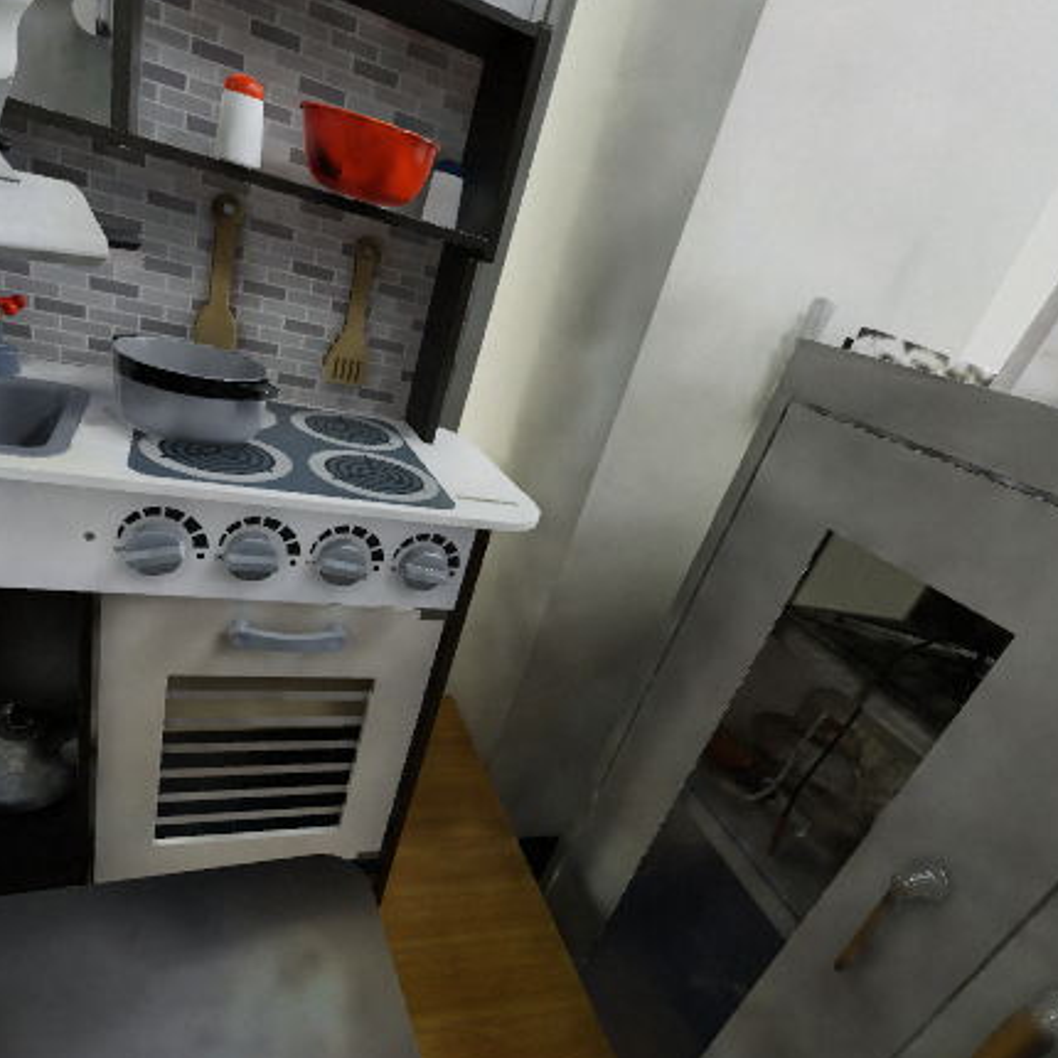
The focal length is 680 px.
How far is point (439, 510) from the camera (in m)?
0.567
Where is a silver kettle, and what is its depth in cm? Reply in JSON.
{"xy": [15, 771], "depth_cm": 69.8}
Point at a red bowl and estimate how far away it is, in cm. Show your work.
Position in the image: (348, 161)
Opposite edges: (302, 140), (425, 177)
Size in the image = √((425 − 302)² + (177 − 140)²) = 128 px
True size ≈ 9.9 cm
Distance = focal length × true size ÷ size in the image = 680 × 9.9 ÷ 128 = 52.6 cm
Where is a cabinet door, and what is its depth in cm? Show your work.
Position in the image: (850, 855)
Opposite edges: (637, 715), (1035, 912)
Size in the image = √((1035 − 637)² + (912 − 715)²) = 444 px
True size ≈ 43.8 cm
Distance = focal length × true size ÷ size in the image = 680 × 43.8 ÷ 444 = 67.1 cm
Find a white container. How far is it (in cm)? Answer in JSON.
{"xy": [249, 94], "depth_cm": 50.5}
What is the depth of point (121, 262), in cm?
63.8
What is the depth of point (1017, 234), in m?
0.896
